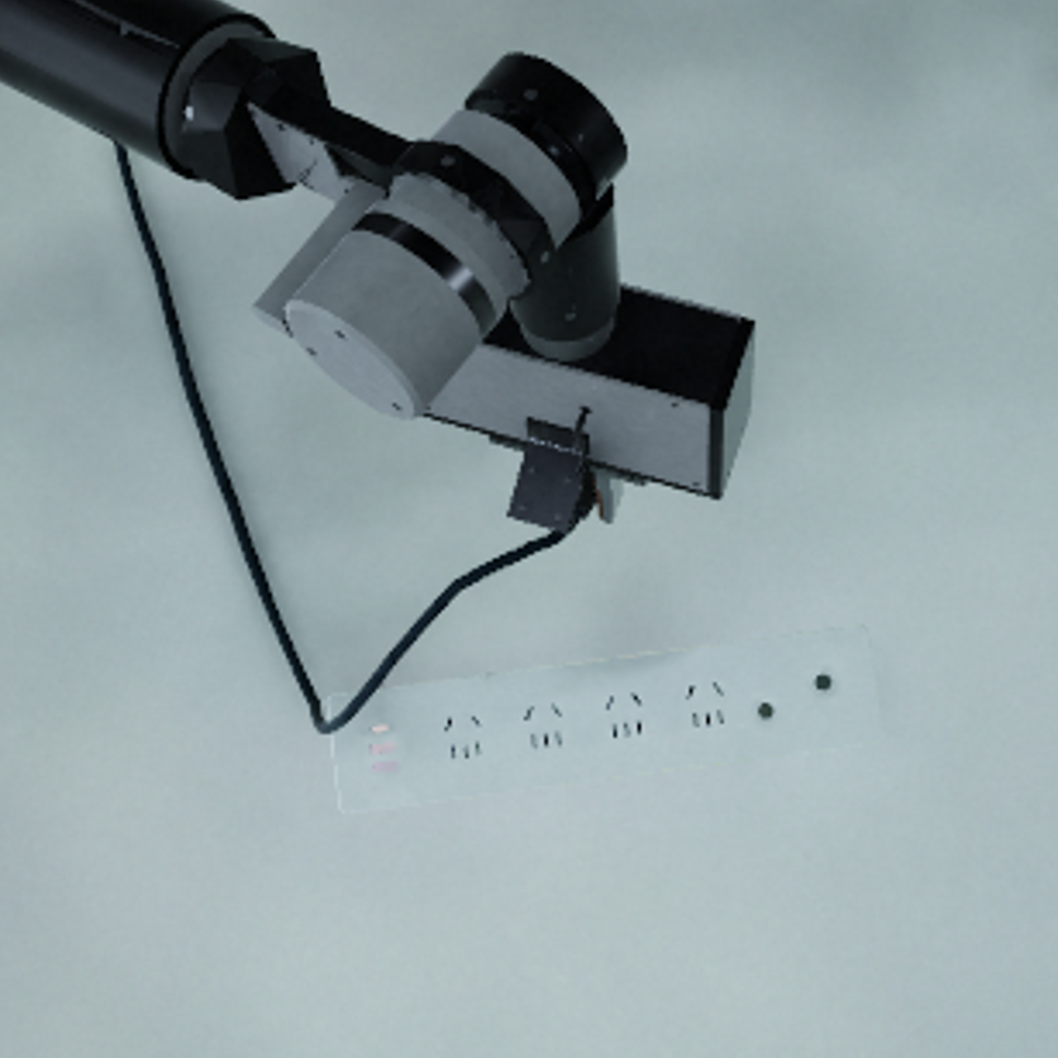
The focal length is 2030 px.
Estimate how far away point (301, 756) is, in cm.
103.5
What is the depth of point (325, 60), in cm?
106.9
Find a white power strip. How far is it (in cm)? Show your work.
Position in the image: (718, 680)
Opposite edges: (335, 755), (874, 683)
Span in the image = √((874 − 335)² + (755 − 683)²) = 544 px
Real span ≈ 27.7 cm
Distance = focal length × real span ÷ span in the image = 2030 × 27.7 ÷ 544 = 103.4 cm
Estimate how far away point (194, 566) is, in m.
1.04
